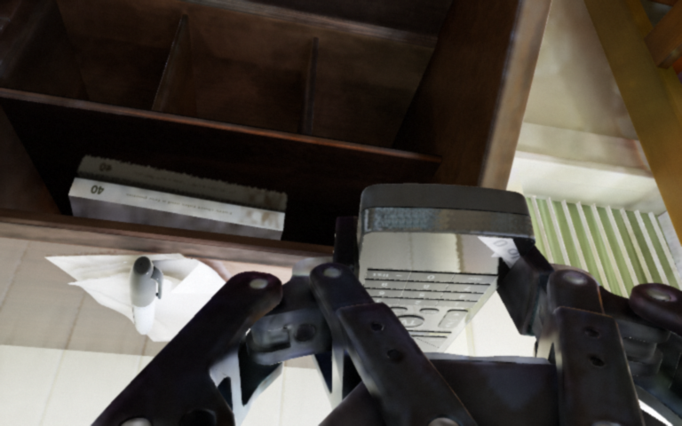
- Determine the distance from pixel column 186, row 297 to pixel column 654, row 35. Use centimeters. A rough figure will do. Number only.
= 88
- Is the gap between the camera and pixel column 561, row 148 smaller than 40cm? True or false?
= false
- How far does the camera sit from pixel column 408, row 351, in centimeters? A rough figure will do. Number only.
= 9
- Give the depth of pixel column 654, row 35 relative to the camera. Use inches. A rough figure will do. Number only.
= 32
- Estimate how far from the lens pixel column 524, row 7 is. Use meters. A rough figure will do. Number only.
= 0.30
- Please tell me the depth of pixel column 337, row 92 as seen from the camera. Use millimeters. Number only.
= 524
